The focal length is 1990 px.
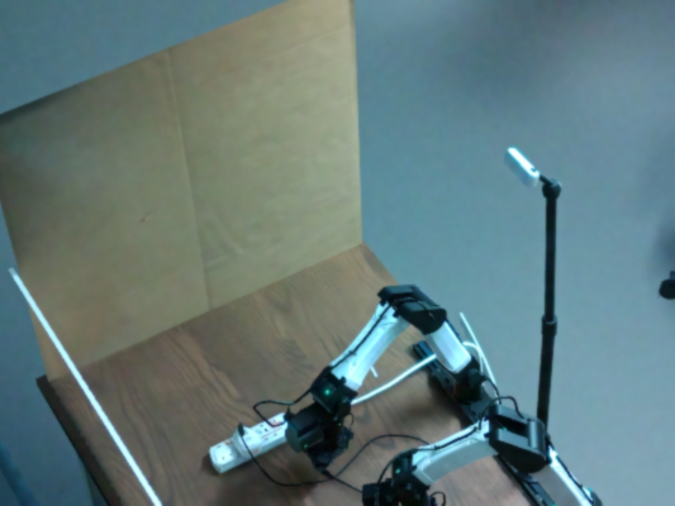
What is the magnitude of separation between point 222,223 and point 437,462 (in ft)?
2.993

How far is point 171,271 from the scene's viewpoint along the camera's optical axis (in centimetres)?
446.9

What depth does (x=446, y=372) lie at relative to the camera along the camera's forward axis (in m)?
4.266

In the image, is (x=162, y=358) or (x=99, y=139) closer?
(x=99, y=139)

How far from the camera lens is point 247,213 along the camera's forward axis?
4.475 metres

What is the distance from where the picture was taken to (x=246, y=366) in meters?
4.489

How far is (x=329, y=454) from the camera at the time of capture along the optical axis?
411.7 centimetres

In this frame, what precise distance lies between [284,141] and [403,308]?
60.3 centimetres

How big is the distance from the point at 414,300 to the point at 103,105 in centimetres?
75.2

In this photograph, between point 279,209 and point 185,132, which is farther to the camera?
point 279,209

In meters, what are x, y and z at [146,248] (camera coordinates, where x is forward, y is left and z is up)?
(4.382, 0.421, 0.010)

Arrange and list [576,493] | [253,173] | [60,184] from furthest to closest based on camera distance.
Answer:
[253,173] > [60,184] > [576,493]

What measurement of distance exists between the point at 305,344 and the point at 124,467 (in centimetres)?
51.4

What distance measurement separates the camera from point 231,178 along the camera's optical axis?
4379 mm

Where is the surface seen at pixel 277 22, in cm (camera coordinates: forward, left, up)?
(415.6, 12.4, 48.3)

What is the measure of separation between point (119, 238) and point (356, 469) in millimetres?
717

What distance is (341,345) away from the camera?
14.808 feet

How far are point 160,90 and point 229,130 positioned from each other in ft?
0.761

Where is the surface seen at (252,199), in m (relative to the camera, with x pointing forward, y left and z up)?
(4.454, 0.190, 0.120)

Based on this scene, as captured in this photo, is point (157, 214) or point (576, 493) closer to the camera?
point (576, 493)

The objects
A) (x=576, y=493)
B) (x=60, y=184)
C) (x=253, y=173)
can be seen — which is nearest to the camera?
(x=576, y=493)

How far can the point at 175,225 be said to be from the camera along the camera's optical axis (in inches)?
172.55

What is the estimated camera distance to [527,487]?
4.170m
